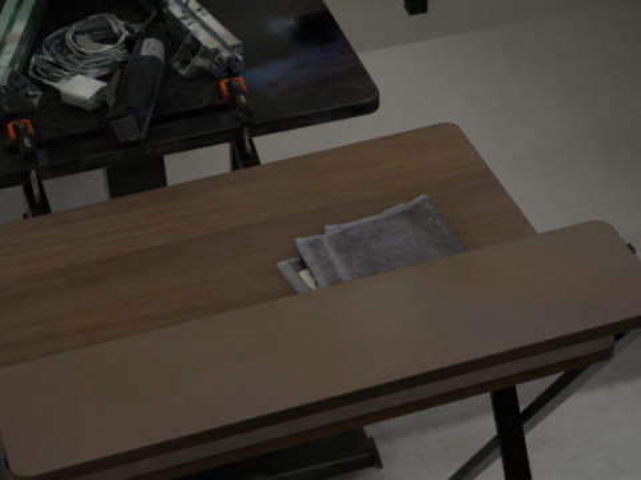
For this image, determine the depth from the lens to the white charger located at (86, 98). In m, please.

2.15

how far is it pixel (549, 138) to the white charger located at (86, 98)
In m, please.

1.40

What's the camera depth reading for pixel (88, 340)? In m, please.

1.84

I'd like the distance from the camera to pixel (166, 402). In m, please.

1.57

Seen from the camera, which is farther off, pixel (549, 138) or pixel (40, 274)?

pixel (549, 138)

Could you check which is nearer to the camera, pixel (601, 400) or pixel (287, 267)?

pixel (287, 267)

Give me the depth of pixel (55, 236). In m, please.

1.99

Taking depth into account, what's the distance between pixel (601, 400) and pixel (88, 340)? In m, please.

1.16

